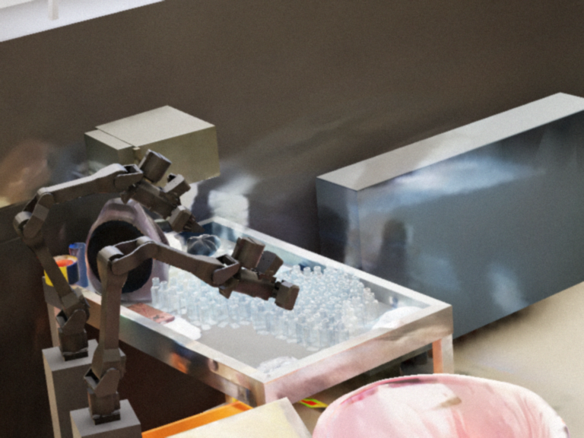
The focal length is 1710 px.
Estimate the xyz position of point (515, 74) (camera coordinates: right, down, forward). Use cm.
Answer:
(75.2, -48.4, 574.9)

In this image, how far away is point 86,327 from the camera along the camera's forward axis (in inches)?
191.65

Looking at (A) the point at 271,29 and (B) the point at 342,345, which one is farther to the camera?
(A) the point at 271,29

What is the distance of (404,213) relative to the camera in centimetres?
528.7

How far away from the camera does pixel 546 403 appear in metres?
3.969

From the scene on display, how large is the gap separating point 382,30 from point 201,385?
4.038 feet

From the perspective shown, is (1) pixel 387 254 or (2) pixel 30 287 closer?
(2) pixel 30 287

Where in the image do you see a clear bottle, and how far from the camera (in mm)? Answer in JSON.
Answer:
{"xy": [261, 315], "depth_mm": 4339}

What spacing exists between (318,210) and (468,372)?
0.817 meters

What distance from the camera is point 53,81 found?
4612 millimetres

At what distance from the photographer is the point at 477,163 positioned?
5440 millimetres

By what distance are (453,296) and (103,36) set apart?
5.007 feet

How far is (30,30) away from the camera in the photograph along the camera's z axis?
457.6cm

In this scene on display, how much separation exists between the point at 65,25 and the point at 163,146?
0.419m

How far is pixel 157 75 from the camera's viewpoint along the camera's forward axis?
189.82 inches

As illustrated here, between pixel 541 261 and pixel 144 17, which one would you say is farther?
pixel 541 261

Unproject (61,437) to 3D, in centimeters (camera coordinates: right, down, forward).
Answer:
(-58.2, 55.3, 433.0)

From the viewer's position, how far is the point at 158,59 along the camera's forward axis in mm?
4812
